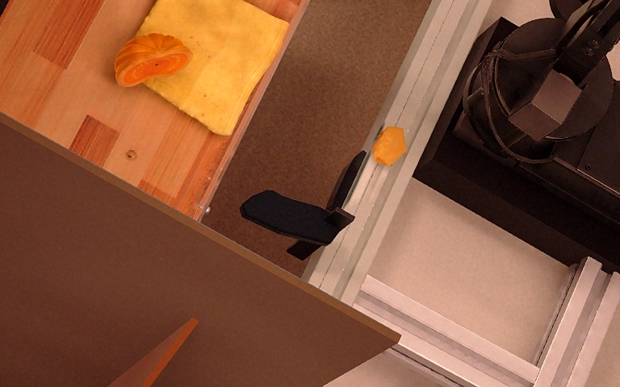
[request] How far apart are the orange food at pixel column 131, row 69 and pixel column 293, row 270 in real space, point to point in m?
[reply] Roughly 0.63m
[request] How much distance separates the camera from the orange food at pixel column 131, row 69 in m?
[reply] Roughly 1.76m
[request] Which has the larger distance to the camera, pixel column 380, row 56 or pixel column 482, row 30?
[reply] Pixel column 380, row 56
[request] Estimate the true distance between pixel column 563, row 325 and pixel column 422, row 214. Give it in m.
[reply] Roughly 0.15m
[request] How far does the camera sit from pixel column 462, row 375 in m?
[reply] Roughly 1.84m
